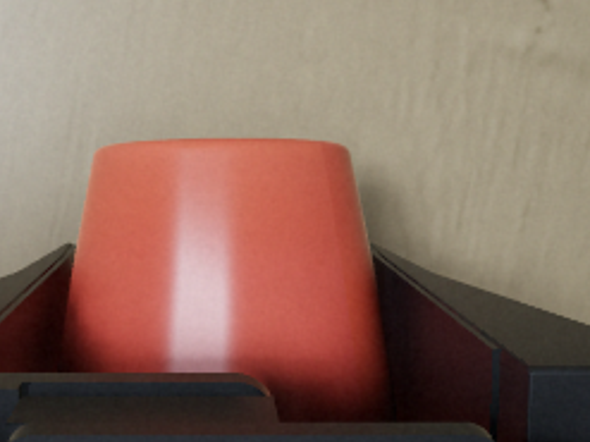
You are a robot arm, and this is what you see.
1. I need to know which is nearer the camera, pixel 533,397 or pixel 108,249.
pixel 533,397
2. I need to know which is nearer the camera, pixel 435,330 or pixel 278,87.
pixel 435,330
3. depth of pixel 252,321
13.2 cm
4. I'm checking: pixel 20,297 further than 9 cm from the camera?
yep
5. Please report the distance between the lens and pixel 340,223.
14.4 cm
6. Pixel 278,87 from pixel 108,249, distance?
7.8 cm
